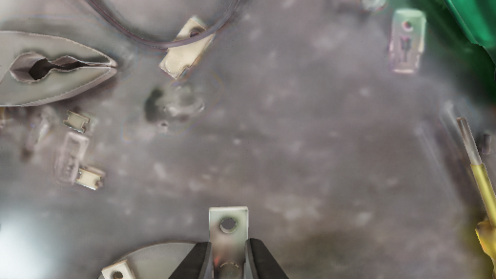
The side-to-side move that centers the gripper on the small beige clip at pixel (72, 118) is 0.07 m left.
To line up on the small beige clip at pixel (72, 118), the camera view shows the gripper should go up.
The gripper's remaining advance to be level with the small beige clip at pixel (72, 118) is 0.04 m.
